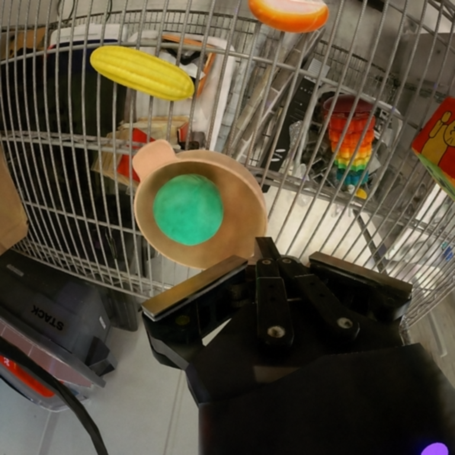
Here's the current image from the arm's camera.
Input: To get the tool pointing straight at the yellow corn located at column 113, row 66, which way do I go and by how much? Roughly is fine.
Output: Shift 11 centimeters to the left and 15 centimeters up.
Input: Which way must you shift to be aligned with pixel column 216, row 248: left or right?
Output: Left.
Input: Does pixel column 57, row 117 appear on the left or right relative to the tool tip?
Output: Left, I think.
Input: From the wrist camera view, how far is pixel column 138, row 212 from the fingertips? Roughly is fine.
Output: 12 centimeters in a straight line.
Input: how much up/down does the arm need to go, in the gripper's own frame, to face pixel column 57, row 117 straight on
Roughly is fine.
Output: A correction of 12 centimeters up.
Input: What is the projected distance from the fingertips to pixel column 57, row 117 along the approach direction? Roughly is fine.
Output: Around 8 centimeters forward.
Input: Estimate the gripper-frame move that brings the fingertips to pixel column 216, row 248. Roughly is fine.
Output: The fingertips will meet pixel column 216, row 248 after a gripper-frame move of 4 centimeters to the left, 3 centimeters down and 7 centimeters forward.
